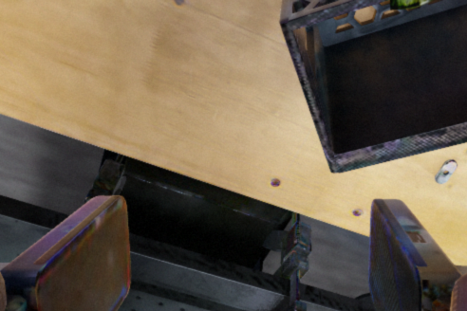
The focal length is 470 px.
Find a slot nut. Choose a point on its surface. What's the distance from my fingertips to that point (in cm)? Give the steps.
Where the fingertips would meet: at (250, 237), depth ≈ 10.5 cm
Slot nut: at (444, 178), depth ≈ 39.3 cm
Forward = object depth - fingertip depth = 39.3 - 10.5 = 28.8 cm
Right of the fingertips ≈ 14.2 cm
Down from the fingertips ≈ -0.8 cm
Distance = √(forward² + right² + down²) = √(28.8² + 14.2² + (-0.8)²) = 32.1 cm
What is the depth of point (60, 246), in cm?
7.1
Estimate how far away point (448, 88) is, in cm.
23.4
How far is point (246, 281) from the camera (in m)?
0.526
